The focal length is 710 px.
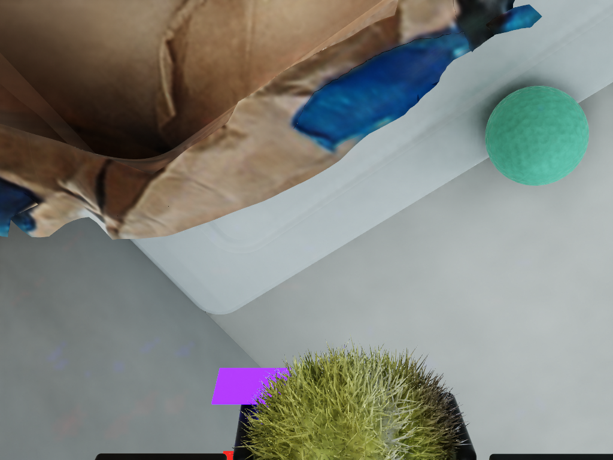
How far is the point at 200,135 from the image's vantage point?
0.303 m

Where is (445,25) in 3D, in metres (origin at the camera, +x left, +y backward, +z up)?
(-0.039, -0.198, 0.057)

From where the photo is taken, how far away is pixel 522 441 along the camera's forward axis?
1.441 feet

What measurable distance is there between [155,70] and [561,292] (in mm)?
241

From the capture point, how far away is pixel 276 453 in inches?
5.70

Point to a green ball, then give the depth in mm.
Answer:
(528, 119), 290 mm

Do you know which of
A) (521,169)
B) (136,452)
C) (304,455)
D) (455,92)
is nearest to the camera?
(304,455)

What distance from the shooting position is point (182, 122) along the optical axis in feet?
1.058

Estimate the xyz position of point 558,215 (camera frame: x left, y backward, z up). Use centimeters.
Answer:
(-12.8, -35.8, 0.7)

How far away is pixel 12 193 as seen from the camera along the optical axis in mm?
222

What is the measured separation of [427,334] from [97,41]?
23.0 centimetres

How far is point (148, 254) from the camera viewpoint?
36.1 centimetres

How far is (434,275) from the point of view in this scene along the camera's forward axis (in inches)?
14.80

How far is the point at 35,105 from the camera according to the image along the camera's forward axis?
0.990 feet

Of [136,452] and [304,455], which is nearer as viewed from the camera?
[304,455]

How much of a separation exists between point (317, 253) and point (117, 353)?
0.370 feet

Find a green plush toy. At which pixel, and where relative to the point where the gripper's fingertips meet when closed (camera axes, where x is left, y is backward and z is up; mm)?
(338, 413), offset (4, 31, 11)

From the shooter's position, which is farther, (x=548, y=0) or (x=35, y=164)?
(x=548, y=0)

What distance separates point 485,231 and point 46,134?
8.48 inches
